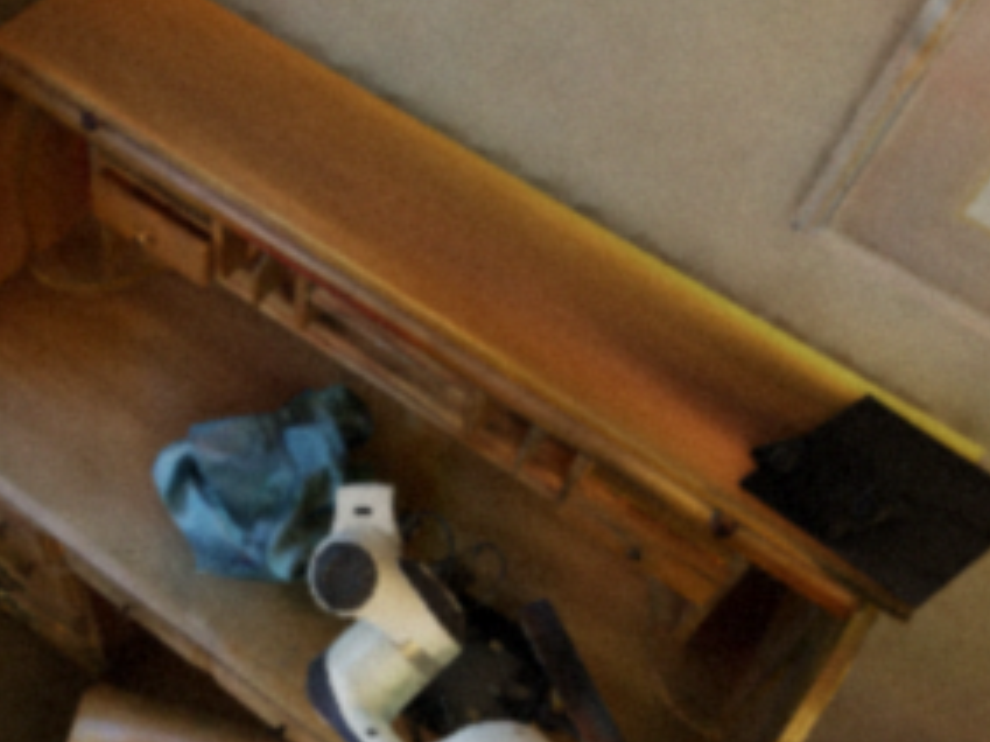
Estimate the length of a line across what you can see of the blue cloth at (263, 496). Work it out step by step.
Real span ≈ 26.6 cm
Edges: (175, 524), (370, 463)
Span in the image = √((370 - 175)² + (524 - 463)²) = 204 px
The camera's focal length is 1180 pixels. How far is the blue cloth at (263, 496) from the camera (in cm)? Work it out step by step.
Distance from the camera = focal length × real span / span in the image = 1180 × 26.6 / 204 = 153.9 cm
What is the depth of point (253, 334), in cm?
176.9
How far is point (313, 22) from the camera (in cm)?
154.1
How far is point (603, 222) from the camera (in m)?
1.470
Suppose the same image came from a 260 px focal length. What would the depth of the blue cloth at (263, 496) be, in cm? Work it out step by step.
Distance from the camera = focal length × real span / span in the image = 260 × 26.6 / 204 = 33.9 cm
